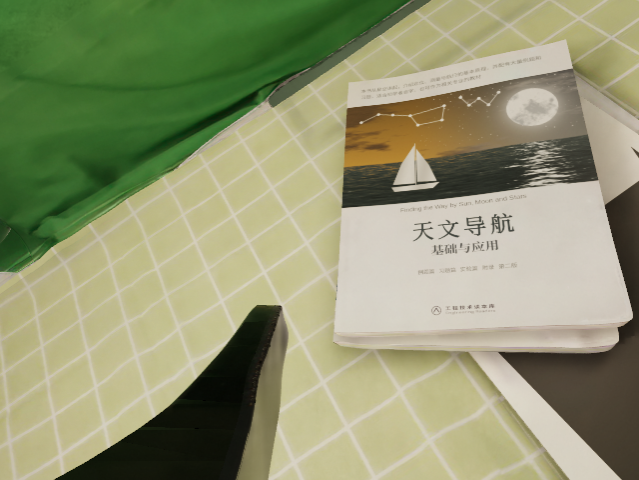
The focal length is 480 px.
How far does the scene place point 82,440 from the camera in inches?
16.49

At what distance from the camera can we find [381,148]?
0.406 metres

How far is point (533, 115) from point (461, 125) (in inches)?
2.13

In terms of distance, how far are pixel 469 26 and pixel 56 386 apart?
542 mm

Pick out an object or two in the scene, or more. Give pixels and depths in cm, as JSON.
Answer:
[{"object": "white book", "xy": [440, 169], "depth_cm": 38.0}]

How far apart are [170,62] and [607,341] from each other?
45.1 cm

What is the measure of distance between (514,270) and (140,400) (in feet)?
1.074

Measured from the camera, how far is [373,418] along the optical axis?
0.348m

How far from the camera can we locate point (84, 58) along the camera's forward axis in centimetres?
44.1

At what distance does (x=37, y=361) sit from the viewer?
0.477m

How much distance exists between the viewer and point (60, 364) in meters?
0.466

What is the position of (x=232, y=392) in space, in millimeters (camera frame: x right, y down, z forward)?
(-14, 24, 76)

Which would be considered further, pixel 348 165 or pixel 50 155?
pixel 50 155

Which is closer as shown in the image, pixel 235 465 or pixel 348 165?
pixel 235 465

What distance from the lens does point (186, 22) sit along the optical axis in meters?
0.461

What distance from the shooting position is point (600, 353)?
0.313 m

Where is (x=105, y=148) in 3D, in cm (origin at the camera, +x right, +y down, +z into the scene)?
(-23.4, -10.0, 52.0)

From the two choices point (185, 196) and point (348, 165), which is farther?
point (185, 196)
